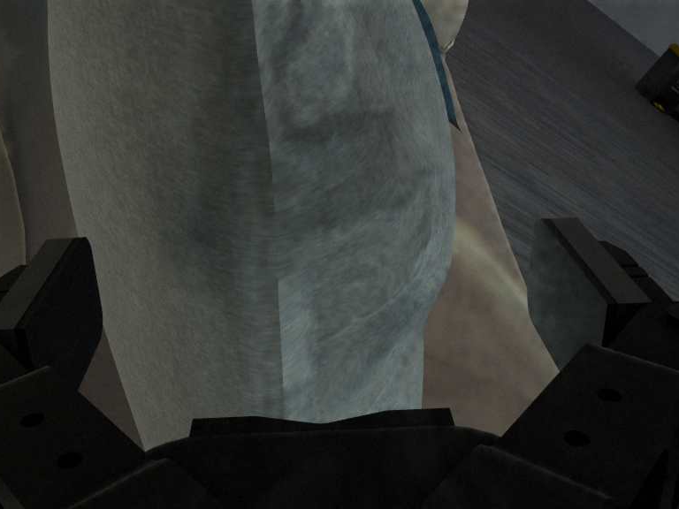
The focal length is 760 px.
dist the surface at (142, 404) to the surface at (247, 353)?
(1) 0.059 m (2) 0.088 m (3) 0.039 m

2

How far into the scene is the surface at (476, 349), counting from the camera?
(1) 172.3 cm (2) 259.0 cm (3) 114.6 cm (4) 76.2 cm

4

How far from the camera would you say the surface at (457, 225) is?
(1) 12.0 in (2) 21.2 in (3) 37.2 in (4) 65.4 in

3

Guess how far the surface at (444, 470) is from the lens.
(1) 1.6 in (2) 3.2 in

2

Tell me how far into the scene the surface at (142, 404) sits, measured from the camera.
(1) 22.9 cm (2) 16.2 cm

1

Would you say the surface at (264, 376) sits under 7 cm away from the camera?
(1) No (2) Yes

1

